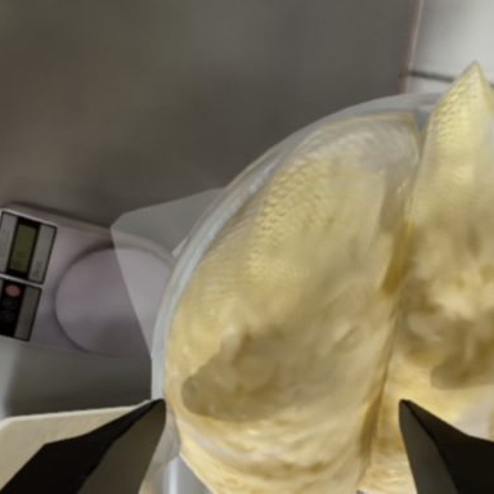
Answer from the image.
To reach the spot at (x=206, y=467), the hand has to go left.
Along the gripper's pointing direction, the spot at (x=206, y=467) lies ahead of the fingertips by one centimetre.
Measured left/right from the fingertips, the spot at (x=248, y=187) sits one centimetre to the left.
Projected onto the approach axis, the distance from the fingertips to the spot at (x=248, y=187) comes to two centimetres.
